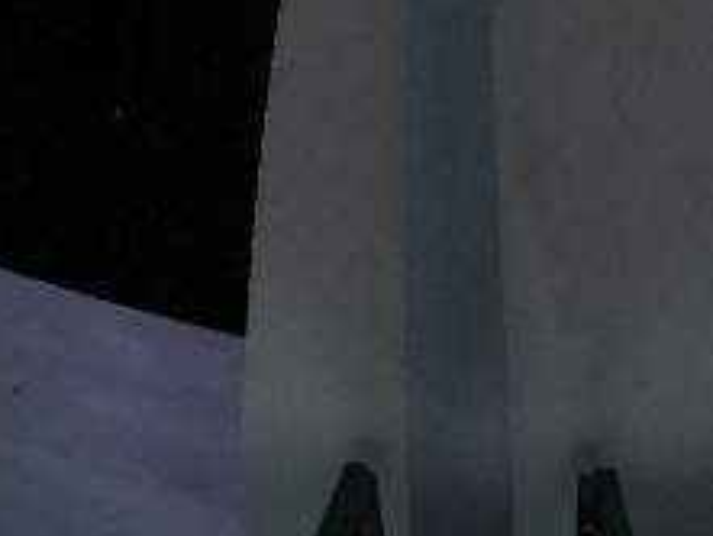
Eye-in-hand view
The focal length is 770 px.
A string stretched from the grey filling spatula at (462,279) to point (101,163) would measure 18.0 inches.
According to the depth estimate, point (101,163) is 21.4 inches from the camera.
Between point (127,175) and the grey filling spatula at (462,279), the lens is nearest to the grey filling spatula at (462,279).
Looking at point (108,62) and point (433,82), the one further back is point (108,62).
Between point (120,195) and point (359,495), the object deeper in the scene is point (120,195).
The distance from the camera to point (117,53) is 19.5 inches.
